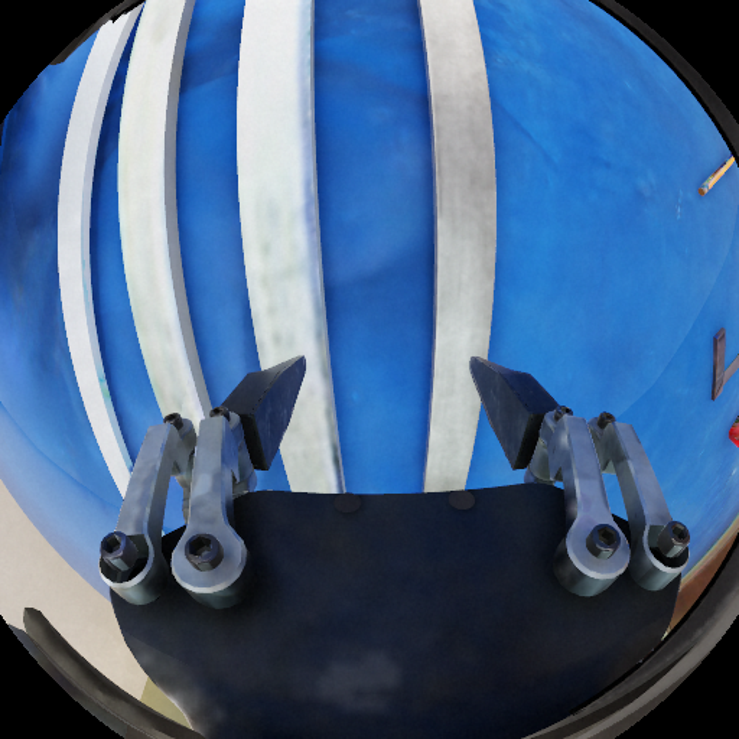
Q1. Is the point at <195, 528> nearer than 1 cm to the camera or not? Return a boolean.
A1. False

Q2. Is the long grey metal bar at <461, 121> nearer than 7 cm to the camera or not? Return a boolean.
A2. False

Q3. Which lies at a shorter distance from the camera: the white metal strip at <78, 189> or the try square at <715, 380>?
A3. white metal strip

